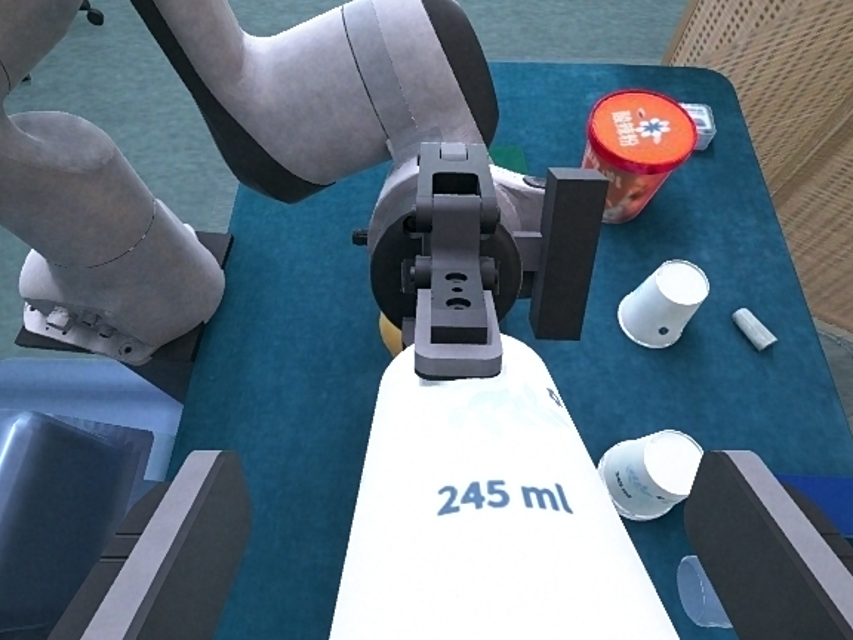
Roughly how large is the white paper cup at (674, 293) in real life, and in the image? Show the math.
Actual size ≈ 10.4 cm
Edges: (630, 338), (699, 269)
Apparent size = √((699 − 630)² + (338 − 269)²) = 98 px
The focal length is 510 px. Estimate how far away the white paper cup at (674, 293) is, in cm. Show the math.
Depth = focal length × actual size ÷ apparent size = 510 × 10.4 ÷ 98 = 54.1 cm
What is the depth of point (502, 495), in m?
0.09
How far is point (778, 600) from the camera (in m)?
0.07
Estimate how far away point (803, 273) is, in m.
1.25
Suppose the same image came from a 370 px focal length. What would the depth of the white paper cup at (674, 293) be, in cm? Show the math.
Depth = focal length × actual size ÷ apparent size = 370 × 10.4 ÷ 98 = 39.3 cm
